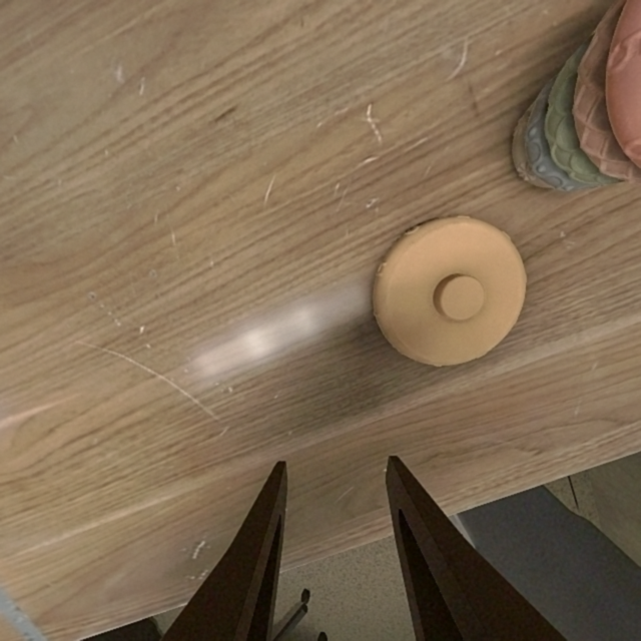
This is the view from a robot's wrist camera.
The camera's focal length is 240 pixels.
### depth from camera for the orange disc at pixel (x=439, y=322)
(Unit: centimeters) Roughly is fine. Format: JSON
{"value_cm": 14}

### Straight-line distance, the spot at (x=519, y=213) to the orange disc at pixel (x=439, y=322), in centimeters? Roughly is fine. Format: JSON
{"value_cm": 9}

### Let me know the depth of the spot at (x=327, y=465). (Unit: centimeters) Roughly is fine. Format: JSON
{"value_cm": 19}

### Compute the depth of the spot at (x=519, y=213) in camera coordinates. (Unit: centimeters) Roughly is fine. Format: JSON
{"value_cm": 15}

